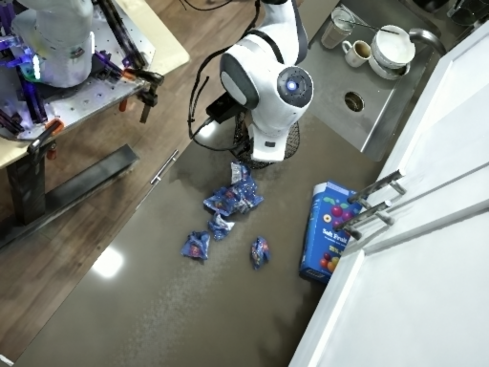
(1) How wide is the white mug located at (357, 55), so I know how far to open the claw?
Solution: approx. 0.10 meters
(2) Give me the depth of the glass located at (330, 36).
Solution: approx. 1.69 meters
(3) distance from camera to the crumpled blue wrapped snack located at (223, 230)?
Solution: approx. 1.10 meters
